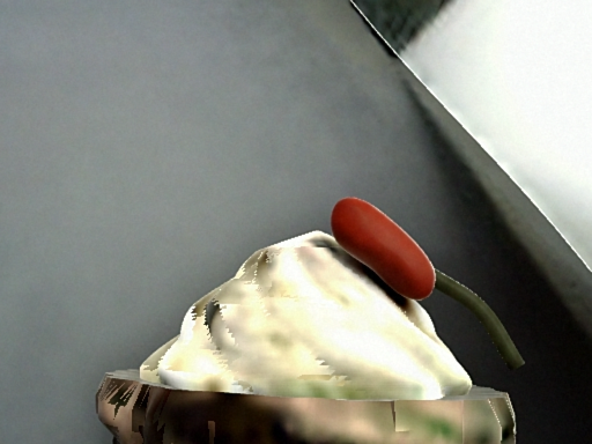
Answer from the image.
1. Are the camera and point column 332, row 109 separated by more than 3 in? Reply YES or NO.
YES
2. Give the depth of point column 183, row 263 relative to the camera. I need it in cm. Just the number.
11.6
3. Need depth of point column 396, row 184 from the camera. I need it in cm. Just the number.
13.2
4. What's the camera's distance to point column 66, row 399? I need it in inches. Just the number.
4.0
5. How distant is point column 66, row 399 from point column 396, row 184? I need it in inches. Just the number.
3.4
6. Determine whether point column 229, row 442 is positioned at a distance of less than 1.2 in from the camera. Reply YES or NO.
NO
